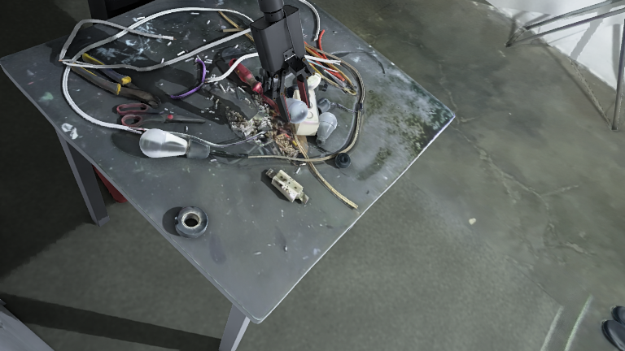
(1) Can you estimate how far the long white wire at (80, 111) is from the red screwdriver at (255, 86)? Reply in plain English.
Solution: Somewhere around 39.7 cm.
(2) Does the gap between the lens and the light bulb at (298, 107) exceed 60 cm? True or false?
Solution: True.
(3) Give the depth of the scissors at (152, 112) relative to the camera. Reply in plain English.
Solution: It's about 102.8 cm away.
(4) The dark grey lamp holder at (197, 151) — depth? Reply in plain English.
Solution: It's 97.8 cm away.
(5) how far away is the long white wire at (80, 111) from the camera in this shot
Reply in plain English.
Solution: It's roughly 97.7 cm from the lens.
